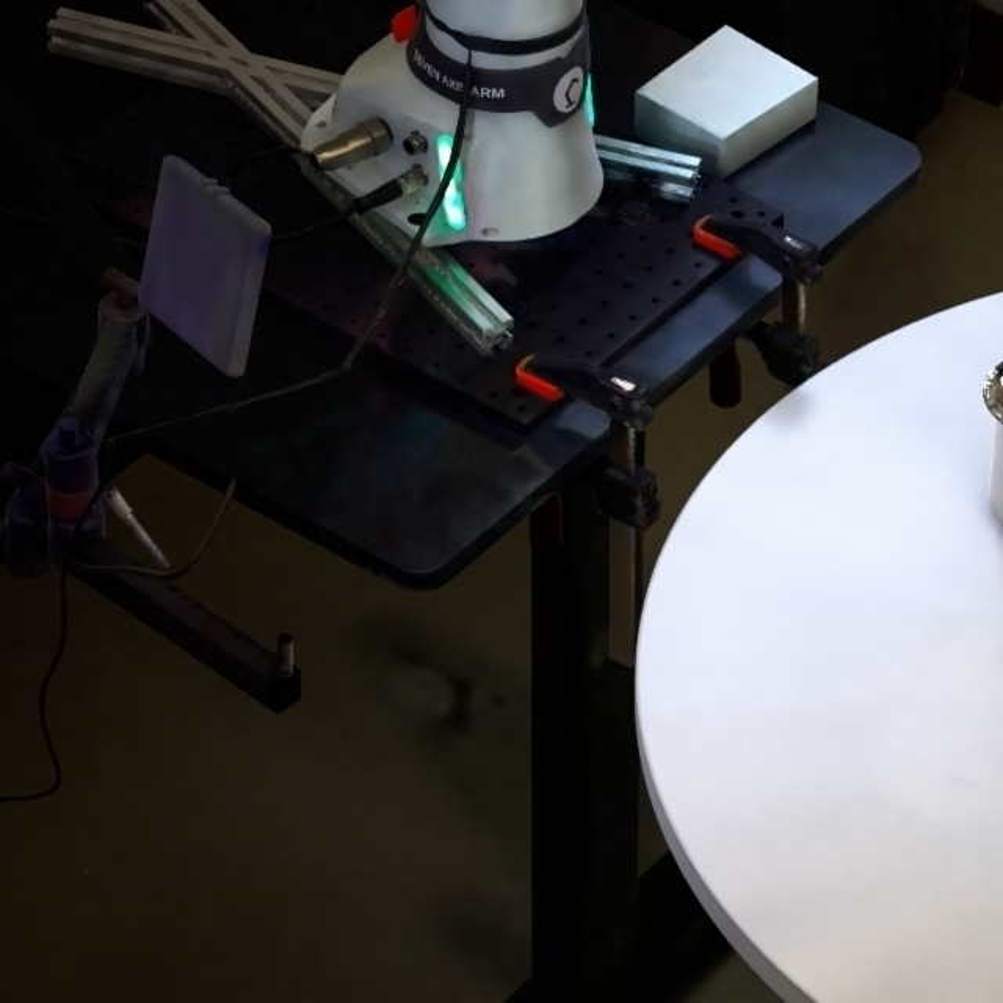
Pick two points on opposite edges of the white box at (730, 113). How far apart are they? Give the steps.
Physical span ≈ 9.7 cm
Endpoints: (686, 53), (760, 153)
Span in the image = √((760 - 686)² + (153 - 53)²) = 124 px
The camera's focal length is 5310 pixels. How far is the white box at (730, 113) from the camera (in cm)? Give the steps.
Depth = focal length · physical span / span in the image = 5310 · 9.7 / 124 = 415.4 cm
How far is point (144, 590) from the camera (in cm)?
317.2
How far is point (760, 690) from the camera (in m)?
3.567
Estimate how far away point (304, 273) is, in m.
3.801
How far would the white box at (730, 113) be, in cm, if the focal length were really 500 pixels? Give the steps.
Depth = focal length · physical span / span in the image = 500 · 9.7 / 124 = 39.1 cm
